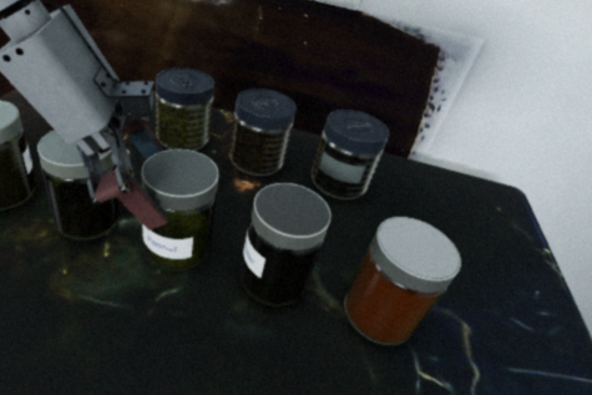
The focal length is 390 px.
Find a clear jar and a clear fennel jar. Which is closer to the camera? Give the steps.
Clear jar: pixel (244, 153), depth ≈ 58.1 cm
Clear fennel jar: pixel (183, 238), depth ≈ 39.6 cm
Depths: 39.6 < 58.1
Closer to the camera: clear fennel jar
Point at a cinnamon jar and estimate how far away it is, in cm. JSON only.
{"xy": [3, 182], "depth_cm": 45.5}
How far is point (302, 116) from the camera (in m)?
0.88
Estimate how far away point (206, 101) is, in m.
0.59
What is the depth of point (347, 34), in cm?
75.8
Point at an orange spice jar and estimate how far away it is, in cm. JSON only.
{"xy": [401, 313], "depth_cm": 36.4}
